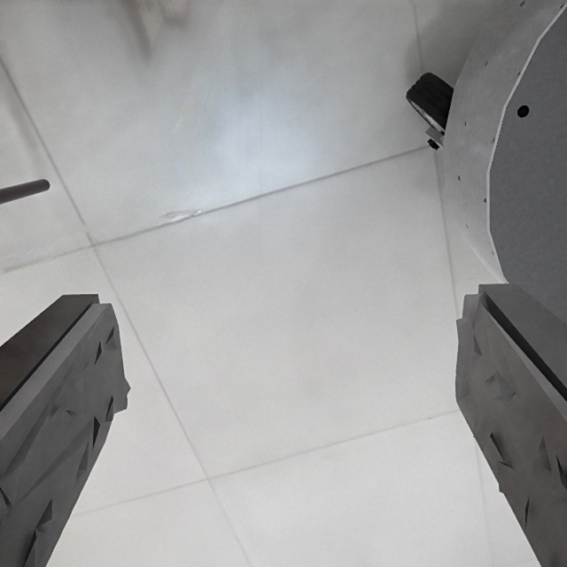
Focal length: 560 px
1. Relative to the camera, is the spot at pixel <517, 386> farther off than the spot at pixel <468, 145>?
No
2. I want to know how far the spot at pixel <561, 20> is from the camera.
533 millimeters
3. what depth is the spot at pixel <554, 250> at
651 millimeters
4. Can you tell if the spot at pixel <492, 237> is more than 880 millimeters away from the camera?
No
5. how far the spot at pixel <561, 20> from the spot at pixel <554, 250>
249 millimeters
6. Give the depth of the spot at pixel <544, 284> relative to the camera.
672 millimeters
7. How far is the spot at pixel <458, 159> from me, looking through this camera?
679 millimeters
